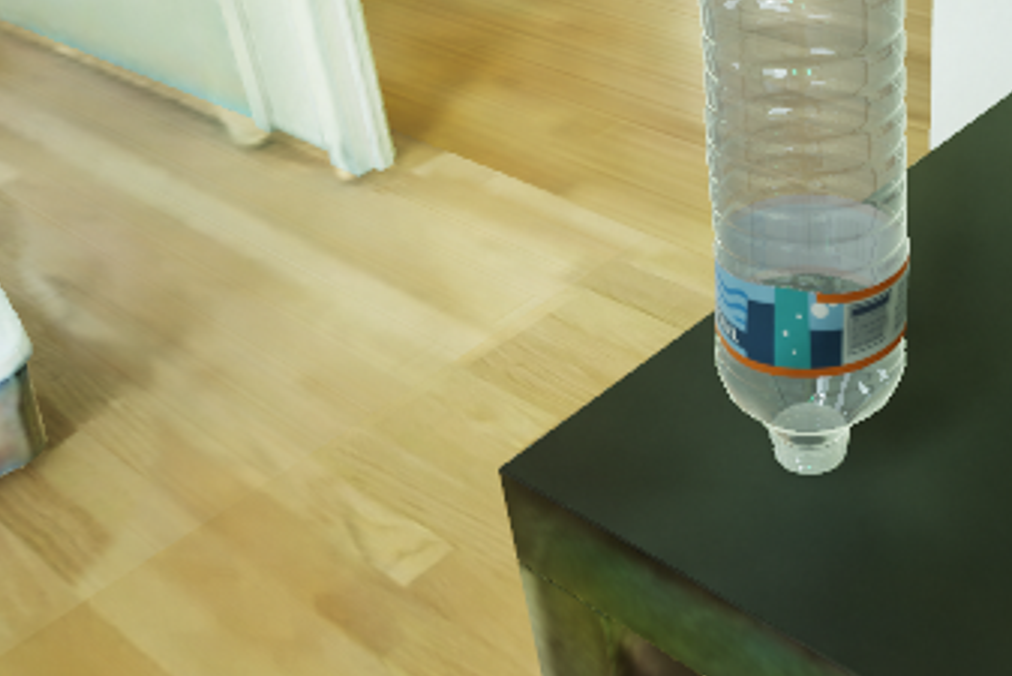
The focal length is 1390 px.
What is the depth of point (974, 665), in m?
0.433
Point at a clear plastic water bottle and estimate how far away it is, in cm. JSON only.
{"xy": [827, 262], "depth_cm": 43.4}
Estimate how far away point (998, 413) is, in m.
0.529
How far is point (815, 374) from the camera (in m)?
0.460
